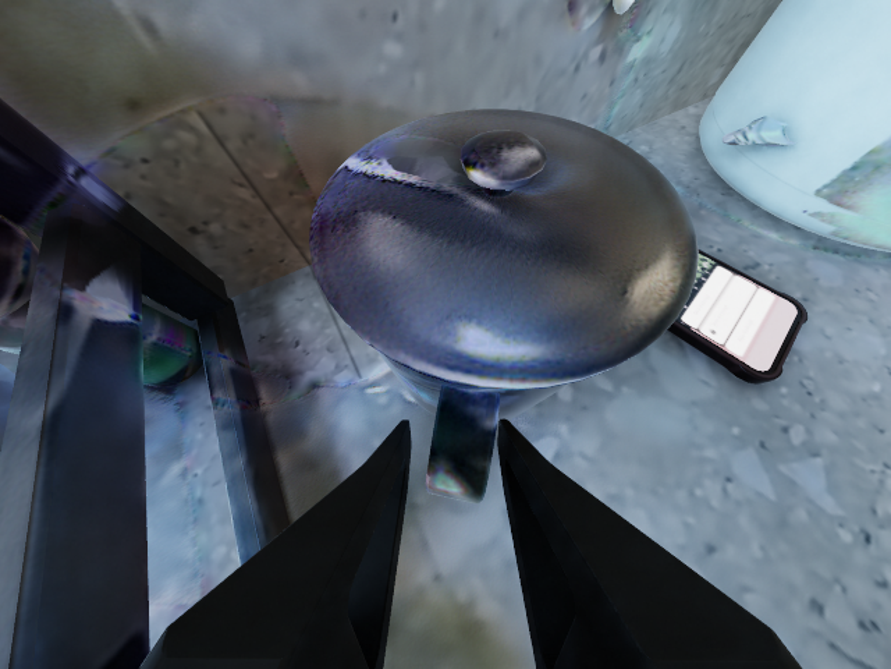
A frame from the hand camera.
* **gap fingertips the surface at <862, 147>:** 0.329 metres
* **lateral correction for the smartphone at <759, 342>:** right
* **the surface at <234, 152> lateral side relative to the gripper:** left
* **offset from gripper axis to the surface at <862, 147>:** 0.275 metres to the right and 0.121 metres up
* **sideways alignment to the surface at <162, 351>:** 0.182 metres to the left
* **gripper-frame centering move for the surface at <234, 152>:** 0.124 metres to the left and 0.112 metres up
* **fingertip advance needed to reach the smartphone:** 0.084 metres
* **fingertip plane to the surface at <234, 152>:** 0.097 metres
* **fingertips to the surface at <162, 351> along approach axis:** 0.062 metres
